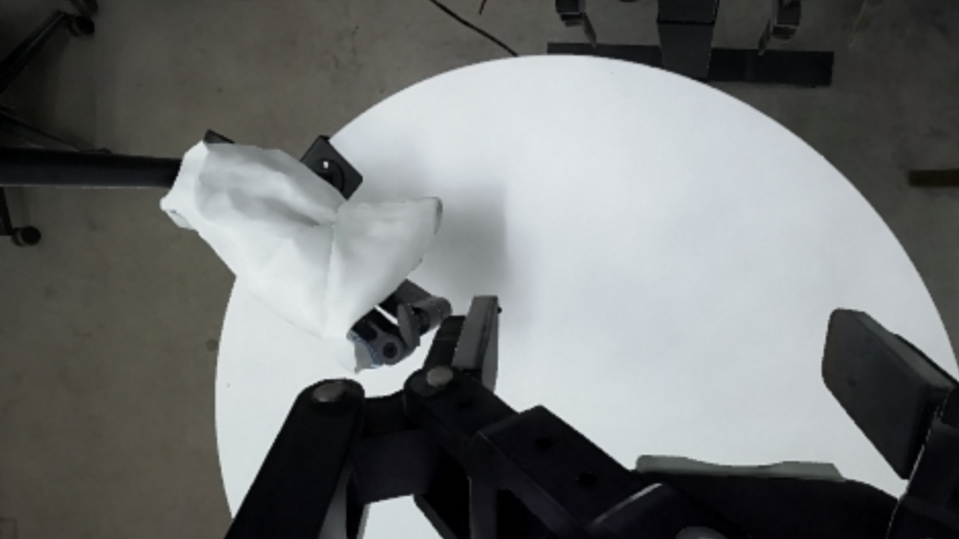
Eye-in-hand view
| the black stand at x=27, y=171 offset from gripper (L/R) | Left: 37.9cm. |
| lateral gap from the jaws to pixel x=365, y=306 | Left: 17.3cm. |
| the white towel at x=277, y=226 fingertip range | 41.6cm. |
| required lateral move for pixel x=392, y=306 | Left. |
